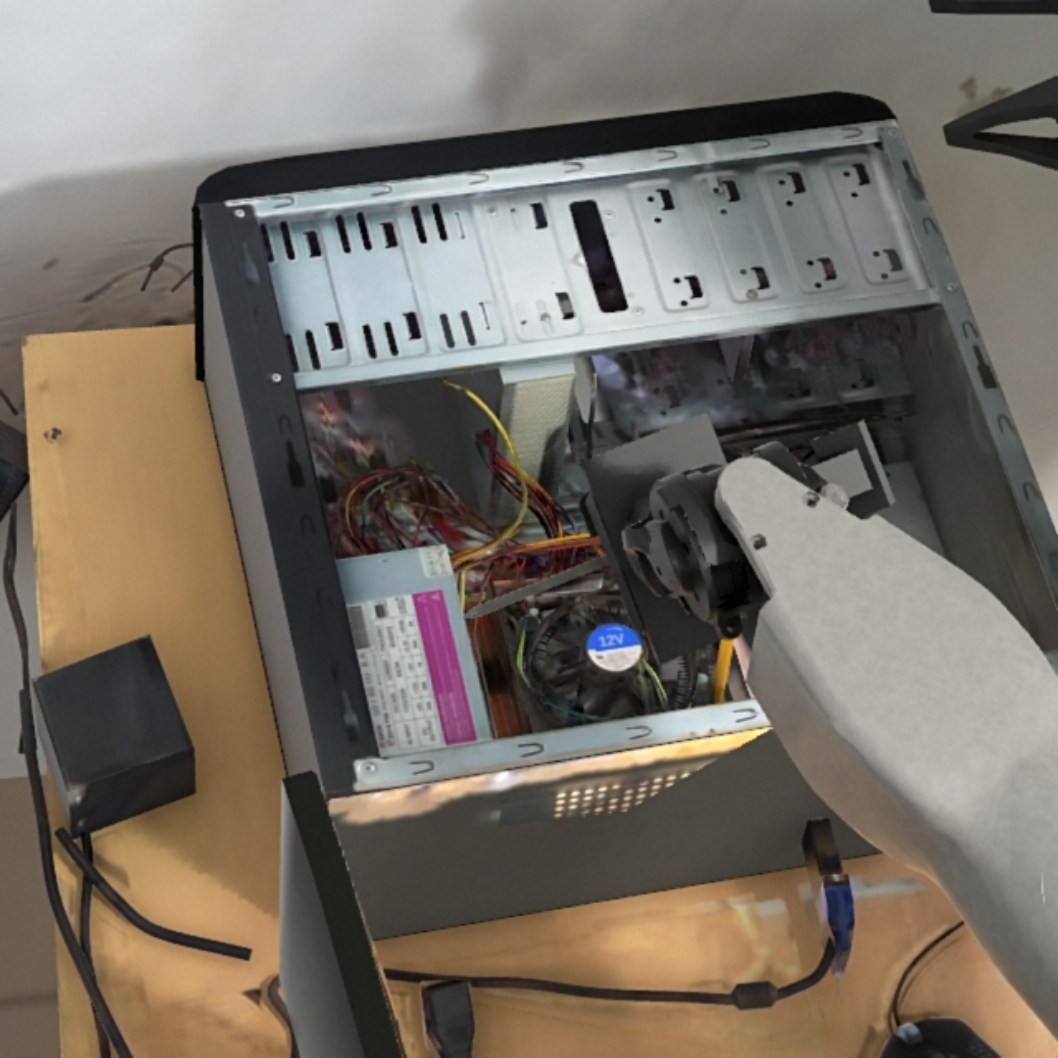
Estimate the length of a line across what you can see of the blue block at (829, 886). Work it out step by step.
Actual size ≈ 8.0 cm
Opposite edges: (816, 818), (846, 965)
Size in pixels = √((846 − 816)² + (965 − 818)²) = 150 px
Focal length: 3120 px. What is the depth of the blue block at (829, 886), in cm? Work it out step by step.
Depth = focal length × actual size / size in pixels = 3120 × 8.0 / 150 = 166.4 cm
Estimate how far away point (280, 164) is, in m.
1.752
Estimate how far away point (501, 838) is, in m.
1.601
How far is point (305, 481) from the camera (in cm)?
162.7
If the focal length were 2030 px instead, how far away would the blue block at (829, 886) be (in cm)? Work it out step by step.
Depth = focal length × actual size / size in pixels = 2030 × 8.0 / 150 = 108.3 cm
